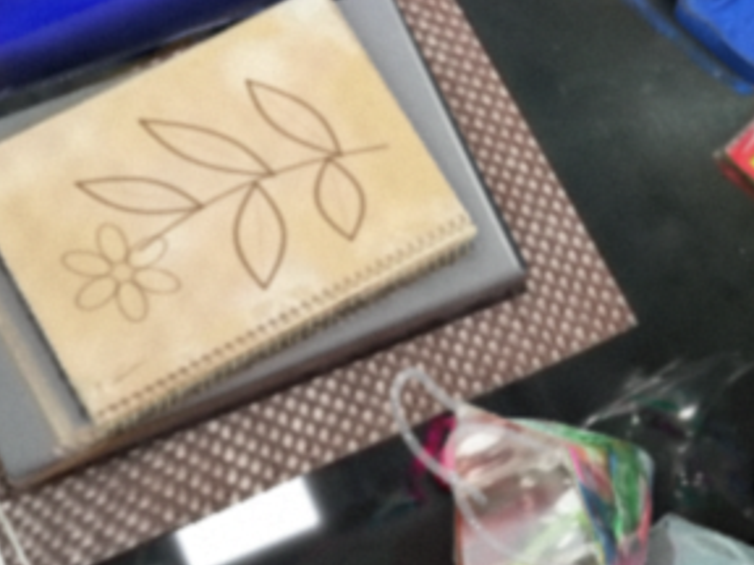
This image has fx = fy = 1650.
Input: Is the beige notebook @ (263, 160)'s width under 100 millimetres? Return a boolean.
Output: False
